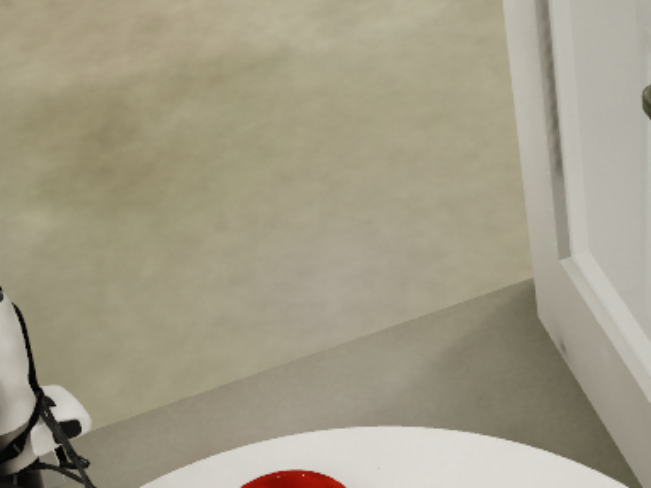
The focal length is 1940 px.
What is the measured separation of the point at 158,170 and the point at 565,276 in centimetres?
101.0

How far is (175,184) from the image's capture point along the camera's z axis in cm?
365.8

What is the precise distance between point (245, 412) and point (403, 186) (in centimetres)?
58.9

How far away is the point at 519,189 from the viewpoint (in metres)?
3.496

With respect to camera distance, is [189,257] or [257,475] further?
[189,257]

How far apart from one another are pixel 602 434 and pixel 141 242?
0.970 meters

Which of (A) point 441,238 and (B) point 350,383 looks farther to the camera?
(A) point 441,238

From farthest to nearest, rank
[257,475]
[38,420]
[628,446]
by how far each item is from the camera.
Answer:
[628,446], [257,475], [38,420]

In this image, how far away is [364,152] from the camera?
3640 millimetres

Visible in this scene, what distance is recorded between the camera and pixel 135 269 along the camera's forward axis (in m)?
3.501

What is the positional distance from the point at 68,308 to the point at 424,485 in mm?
1480

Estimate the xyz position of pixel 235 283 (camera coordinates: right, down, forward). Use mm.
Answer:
(-160, 69, 3433)

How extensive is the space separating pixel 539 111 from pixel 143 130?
1192 millimetres

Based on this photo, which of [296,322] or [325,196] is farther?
[325,196]

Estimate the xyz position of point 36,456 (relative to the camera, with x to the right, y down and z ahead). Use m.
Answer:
(-0.268, 0.197, 1.781)

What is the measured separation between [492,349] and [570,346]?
171mm

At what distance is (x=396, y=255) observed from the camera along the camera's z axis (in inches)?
134.61

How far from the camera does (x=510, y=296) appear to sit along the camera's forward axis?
3301mm

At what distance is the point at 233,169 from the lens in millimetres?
3664

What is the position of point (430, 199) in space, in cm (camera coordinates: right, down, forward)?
(19.0, -8.0, 351.3)

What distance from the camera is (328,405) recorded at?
3.182m

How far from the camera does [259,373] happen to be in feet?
10.699

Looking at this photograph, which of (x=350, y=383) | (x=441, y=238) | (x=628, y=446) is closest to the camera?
(x=628, y=446)
